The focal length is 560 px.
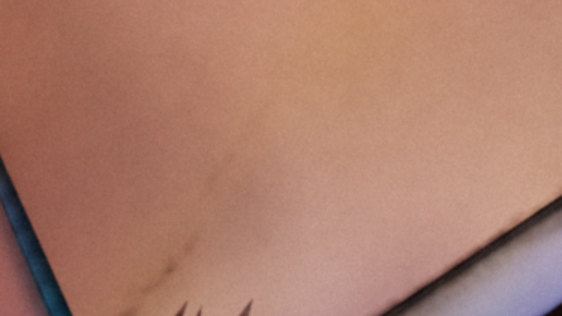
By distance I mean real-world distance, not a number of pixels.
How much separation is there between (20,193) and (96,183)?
26mm

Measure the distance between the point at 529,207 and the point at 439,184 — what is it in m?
0.032

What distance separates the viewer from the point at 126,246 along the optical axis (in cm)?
19.0

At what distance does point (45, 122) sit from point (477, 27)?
177mm

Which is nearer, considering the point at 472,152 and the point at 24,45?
the point at 472,152

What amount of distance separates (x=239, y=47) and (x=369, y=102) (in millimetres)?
58

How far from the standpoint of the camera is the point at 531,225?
0.206 meters

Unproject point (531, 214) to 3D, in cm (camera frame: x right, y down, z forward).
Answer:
(8.8, 2.0, 19.2)

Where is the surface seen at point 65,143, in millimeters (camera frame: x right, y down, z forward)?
(-79, -6, 208)

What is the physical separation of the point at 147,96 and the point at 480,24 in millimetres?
141

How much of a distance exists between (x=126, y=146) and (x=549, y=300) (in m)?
0.161

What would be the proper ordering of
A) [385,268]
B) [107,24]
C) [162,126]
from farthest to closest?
[107,24], [162,126], [385,268]

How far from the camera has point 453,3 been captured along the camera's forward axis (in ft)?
0.779

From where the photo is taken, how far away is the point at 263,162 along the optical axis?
20.3 centimetres

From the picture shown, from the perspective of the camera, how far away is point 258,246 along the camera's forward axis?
189mm

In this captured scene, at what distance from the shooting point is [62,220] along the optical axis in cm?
19.4

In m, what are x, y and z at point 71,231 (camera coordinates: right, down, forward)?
(-0.071, 0.025, 0.193)

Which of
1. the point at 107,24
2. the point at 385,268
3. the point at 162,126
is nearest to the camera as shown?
the point at 385,268

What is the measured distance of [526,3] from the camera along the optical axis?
0.778ft

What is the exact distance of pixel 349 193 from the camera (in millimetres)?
197

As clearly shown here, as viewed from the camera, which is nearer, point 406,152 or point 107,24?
point 406,152

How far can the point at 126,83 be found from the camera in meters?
0.220
